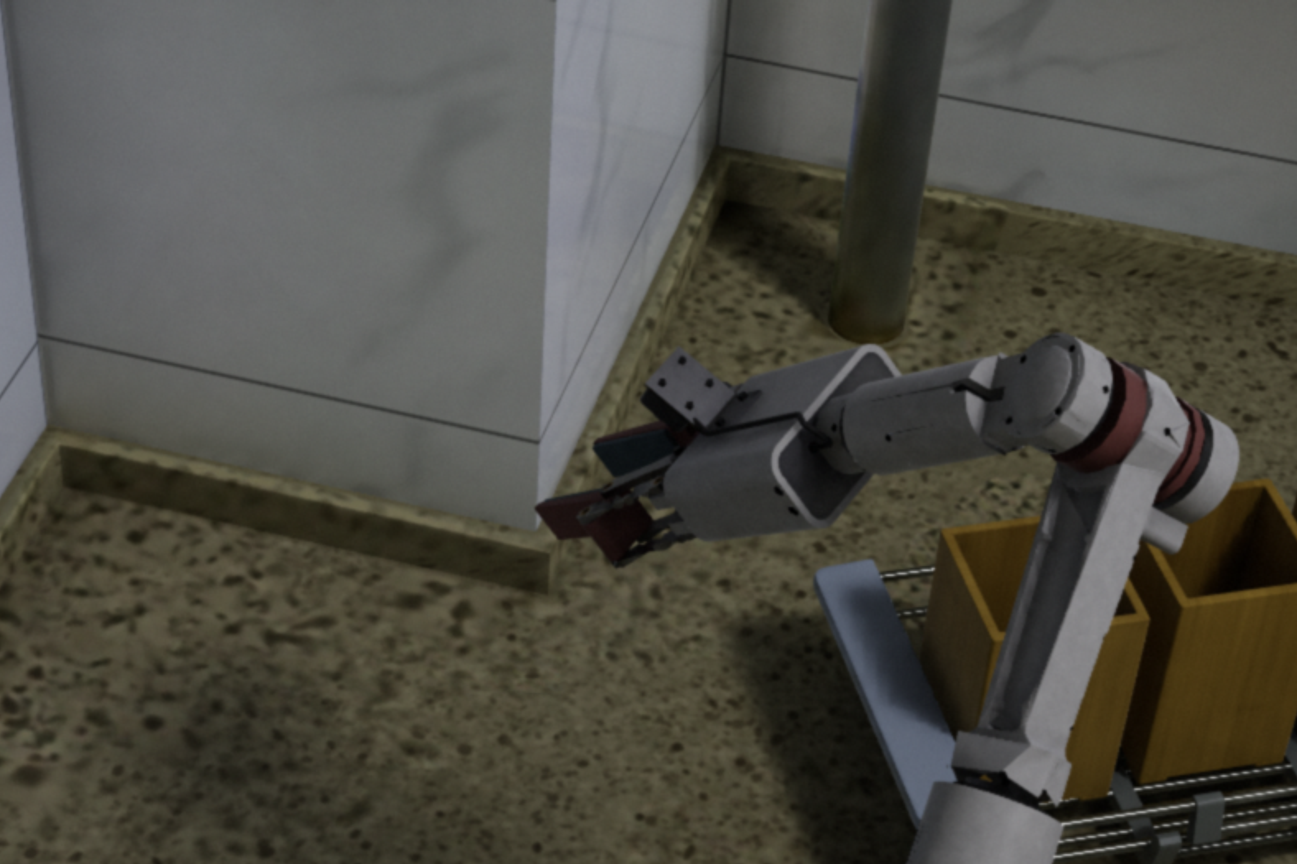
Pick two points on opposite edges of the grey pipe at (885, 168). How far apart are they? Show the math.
Physical size ~ 5.0 cm
Opposite edges: (847, 163), (926, 175)
Size in pixels = sqrt((926 - 847)**2 + (175 - 163)**2) = 80 px
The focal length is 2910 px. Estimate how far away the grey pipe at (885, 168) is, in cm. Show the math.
Depth = focal length * physical size / size in pixels = 2910 * 5.0 / 80 = 181.9 cm
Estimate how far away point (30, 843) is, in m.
1.59
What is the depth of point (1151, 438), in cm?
114.4
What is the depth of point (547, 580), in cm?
173.7
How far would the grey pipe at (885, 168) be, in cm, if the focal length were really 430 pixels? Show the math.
Depth = focal length * physical size / size in pixels = 430 * 5.0 / 80 = 26.9 cm
